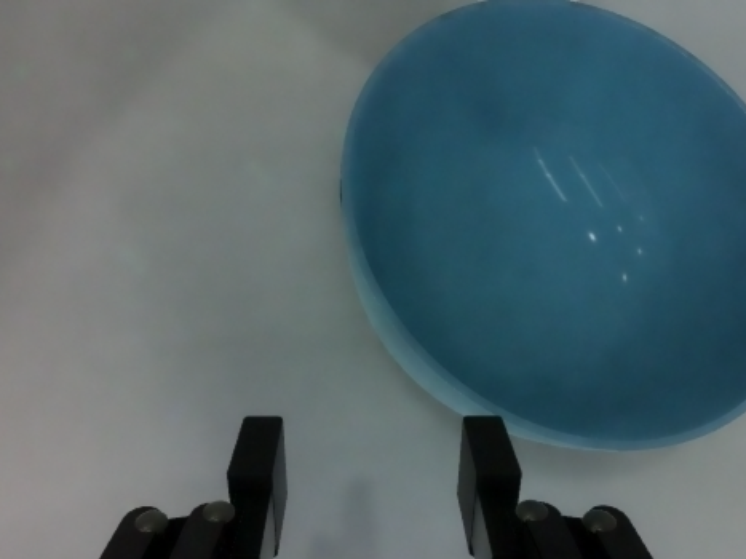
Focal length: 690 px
What's the sideways correction so the jaws line up with the blue bowl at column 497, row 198?
5.3cm right
What's the sideways correction so the jaws line up with point column 694, row 301?
11.9cm right
My hand camera: how far up or down to the blue bowl from my aim?
0.5cm up
In the approach direction, what's the distance between the fingertips and the blue bowl?
16.7cm
tcp to point column 694, row 301 along the approach axis, how far
12.0cm
